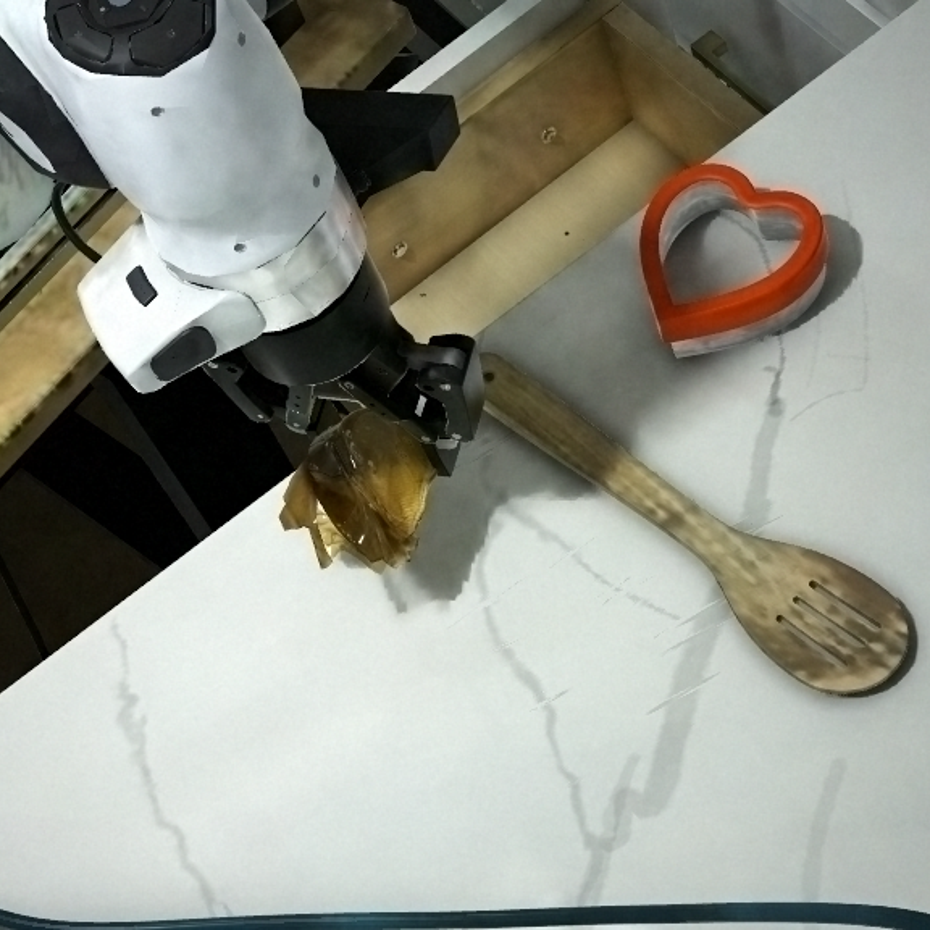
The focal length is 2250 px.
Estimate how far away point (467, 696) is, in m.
1.136
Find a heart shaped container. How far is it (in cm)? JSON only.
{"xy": [719, 186], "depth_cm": 123.0}
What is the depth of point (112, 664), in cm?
120.2
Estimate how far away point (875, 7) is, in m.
1.532
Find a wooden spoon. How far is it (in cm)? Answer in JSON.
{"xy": [762, 591], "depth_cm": 111.5}
